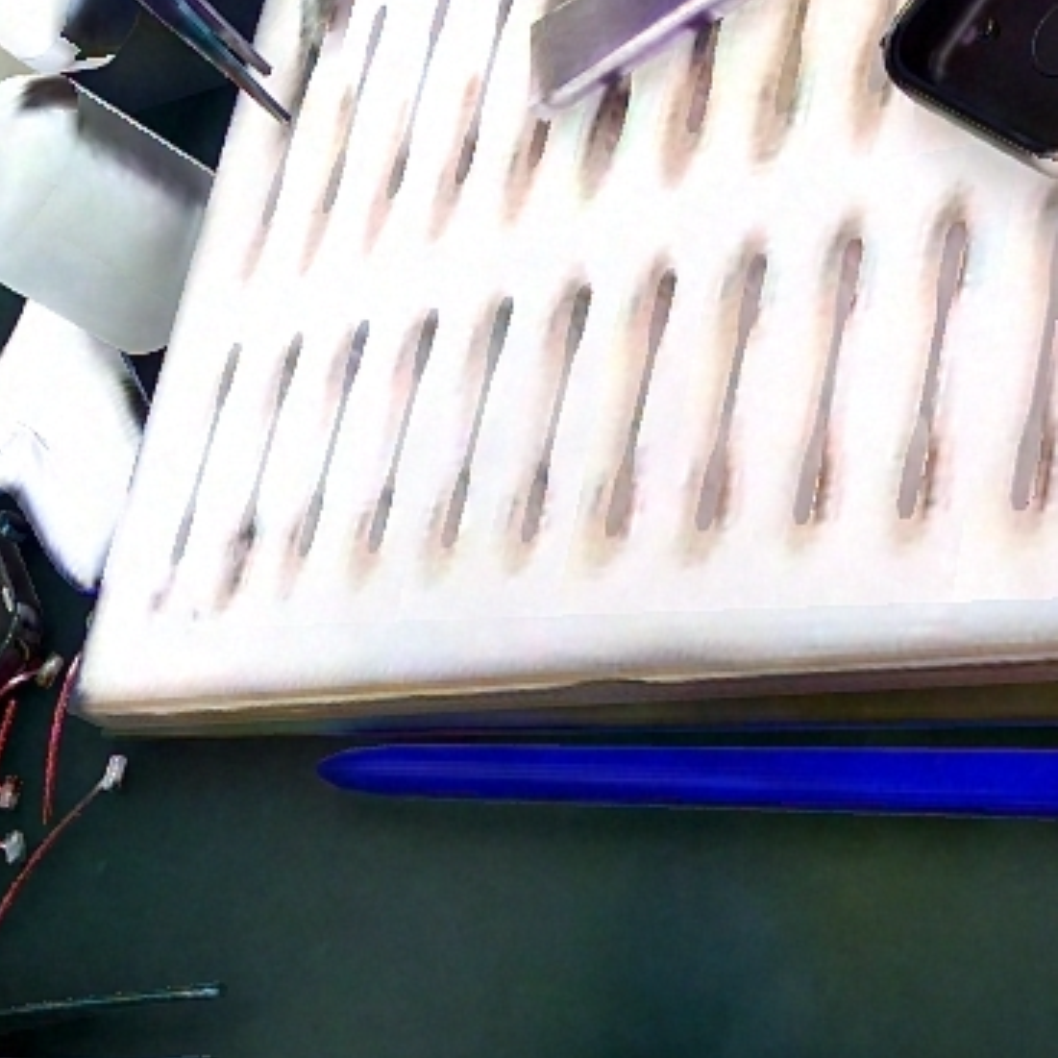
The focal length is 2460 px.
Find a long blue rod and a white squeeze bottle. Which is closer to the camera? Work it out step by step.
Long blue rod: pixel (627, 771), depth: about 34.1 cm
White squeeze bottle: pixel (70, 197), depth: about 45.0 cm
Comparison: 34.1 < 45.0
Answer: long blue rod
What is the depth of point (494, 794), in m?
0.361
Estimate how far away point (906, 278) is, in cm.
33.5
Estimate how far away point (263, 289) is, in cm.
44.3
